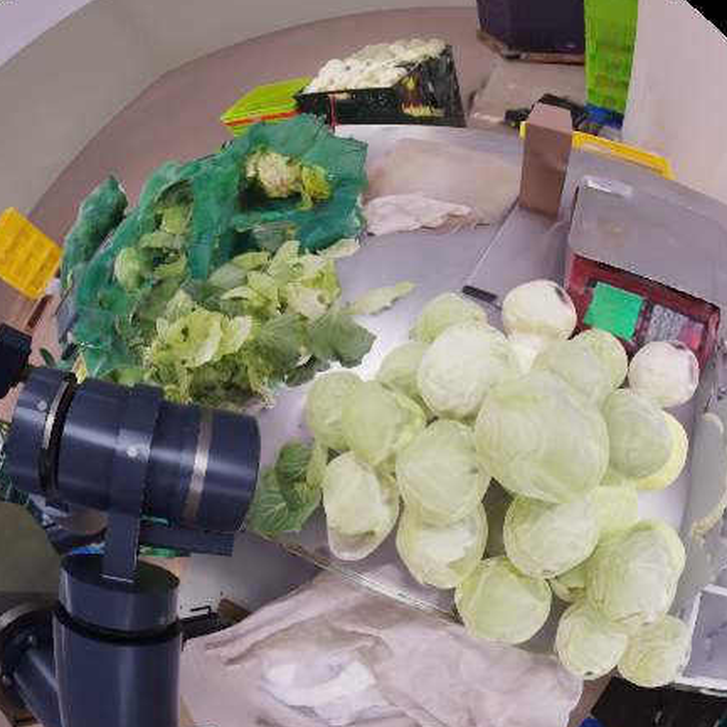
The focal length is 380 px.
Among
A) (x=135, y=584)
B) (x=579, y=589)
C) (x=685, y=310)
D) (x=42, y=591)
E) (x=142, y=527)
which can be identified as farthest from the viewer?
(x=685, y=310)

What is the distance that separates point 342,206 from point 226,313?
38.0 cm

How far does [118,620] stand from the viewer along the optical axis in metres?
0.123

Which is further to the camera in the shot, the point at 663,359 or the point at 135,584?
the point at 663,359

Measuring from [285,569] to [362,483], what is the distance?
711 mm

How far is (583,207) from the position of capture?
0.572m

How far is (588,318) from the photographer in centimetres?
57.8

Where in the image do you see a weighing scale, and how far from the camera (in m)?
[684,233], 0.505 m

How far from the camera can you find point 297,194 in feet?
3.232

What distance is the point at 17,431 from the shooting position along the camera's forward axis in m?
0.122

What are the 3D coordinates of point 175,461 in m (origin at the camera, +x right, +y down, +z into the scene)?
(-0.093, 0.046, 0.164)

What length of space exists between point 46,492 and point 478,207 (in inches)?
35.53

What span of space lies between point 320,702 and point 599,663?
0.462 meters

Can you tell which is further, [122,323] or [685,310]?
[122,323]

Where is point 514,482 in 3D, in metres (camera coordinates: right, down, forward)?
(0.145, 0.108, 0.325)

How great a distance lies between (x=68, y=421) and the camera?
138 mm

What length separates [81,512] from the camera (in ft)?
0.650

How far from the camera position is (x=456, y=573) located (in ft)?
1.316

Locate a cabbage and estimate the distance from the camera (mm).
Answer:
(428, 468), 384 mm

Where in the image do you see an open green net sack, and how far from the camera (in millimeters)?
(231, 212), 851 millimeters
